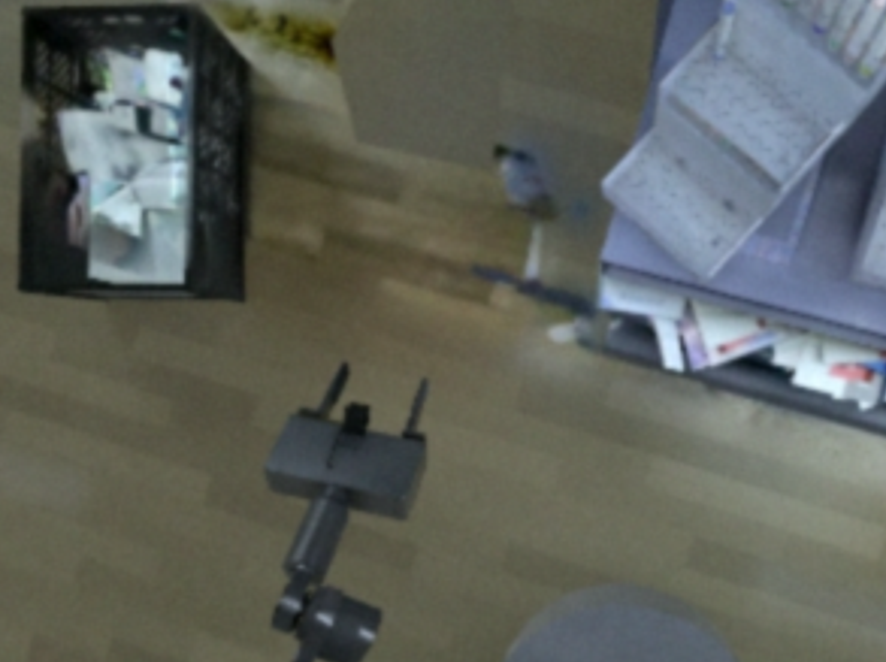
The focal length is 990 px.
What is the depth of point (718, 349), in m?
1.491
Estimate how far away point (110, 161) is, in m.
1.939
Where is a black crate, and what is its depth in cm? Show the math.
Position in the image: (58, 74)
Edge pixels: (132, 298), (136, 3)
Size in pixels = √((136 - 132)² + (298 - 3)²) = 295 px
True size ≈ 55.3 cm
Distance from the camera = focal length × true size / size in pixels = 990 × 55.3 / 295 = 185.6 cm
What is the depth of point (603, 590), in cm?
189.9
